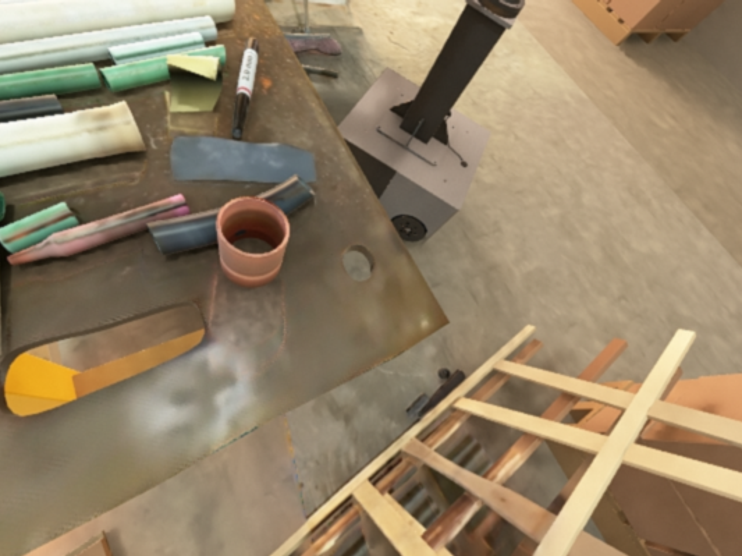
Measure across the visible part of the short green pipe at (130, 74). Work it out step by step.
Real span: about 5.7 cm
Edges: (104, 80), (167, 68)
Span in the image = sqrt((167 - 104)^2 + (80 - 68)^2) = 64 px
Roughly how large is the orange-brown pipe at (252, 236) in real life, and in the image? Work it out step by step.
Real span: about 7.2 cm
Edges: (252, 196), (252, 288)
Span in the image = 288 - 196 = 92 px
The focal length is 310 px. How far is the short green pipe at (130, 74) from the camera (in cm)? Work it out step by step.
Depth = focal length * real span / span in the image = 310 * 5.7 / 64 = 27.6 cm
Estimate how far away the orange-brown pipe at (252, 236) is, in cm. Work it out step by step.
Depth = focal length * real span / span in the image = 310 * 7.2 / 92 = 24.3 cm
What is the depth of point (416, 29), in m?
2.022
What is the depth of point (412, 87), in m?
1.266
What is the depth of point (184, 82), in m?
0.317
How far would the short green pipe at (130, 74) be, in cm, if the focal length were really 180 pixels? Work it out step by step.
Depth = focal length * real span / span in the image = 180 * 5.7 / 64 = 16.0 cm
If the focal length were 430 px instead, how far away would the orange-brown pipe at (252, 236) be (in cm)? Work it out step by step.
Depth = focal length * real span / span in the image = 430 * 7.2 / 92 = 33.7 cm
